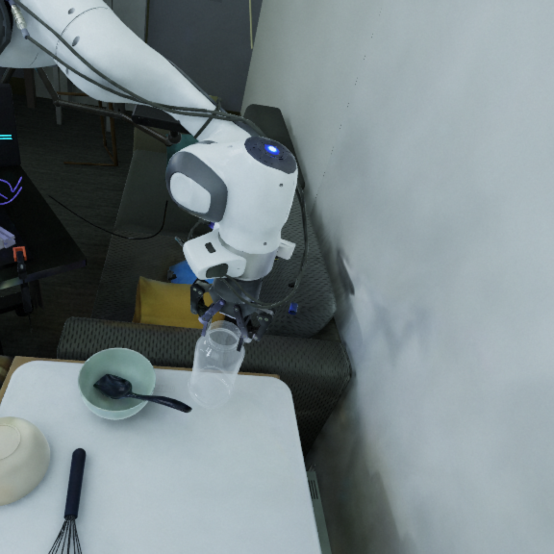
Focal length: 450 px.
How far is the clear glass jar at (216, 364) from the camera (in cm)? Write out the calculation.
True span: about 8.1 cm
Edge pixels: (194, 357), (238, 371)
Span in the image = sqrt((238 - 194)^2 + (371 - 357)^2) = 46 px
Distance = focal length * true span / span in the image = 450 * 8.1 / 46 = 79.2 cm
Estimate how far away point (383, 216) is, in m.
1.117
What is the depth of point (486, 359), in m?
0.724
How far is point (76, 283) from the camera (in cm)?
213.3
